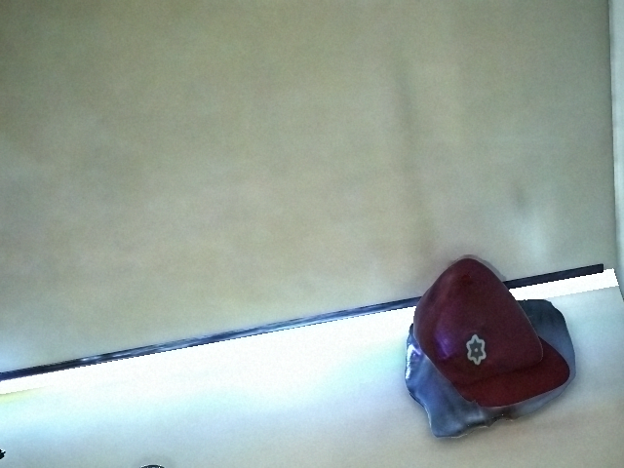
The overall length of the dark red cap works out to 0.24 m.
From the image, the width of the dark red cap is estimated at 0.16 m.
